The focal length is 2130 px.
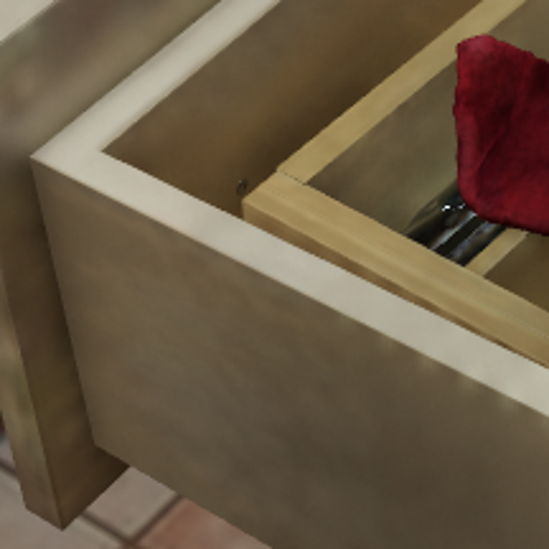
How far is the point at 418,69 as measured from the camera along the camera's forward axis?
71.1cm

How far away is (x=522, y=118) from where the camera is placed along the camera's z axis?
2.244ft

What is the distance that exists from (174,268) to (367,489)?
0.277ft

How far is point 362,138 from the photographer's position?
0.690 metres

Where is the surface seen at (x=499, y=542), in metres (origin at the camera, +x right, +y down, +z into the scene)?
(0.062, 0.073, 0.585)

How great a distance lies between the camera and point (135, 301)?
0.635m

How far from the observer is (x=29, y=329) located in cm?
65.9

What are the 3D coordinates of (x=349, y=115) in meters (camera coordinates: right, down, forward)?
(0.025, -0.052, 0.697)

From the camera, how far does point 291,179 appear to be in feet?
2.226

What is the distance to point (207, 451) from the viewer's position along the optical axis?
66.4 centimetres

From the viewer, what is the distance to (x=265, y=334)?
0.598 m

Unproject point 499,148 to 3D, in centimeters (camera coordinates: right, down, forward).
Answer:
(7.2, -4.0, 68.0)

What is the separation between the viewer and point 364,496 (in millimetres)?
617
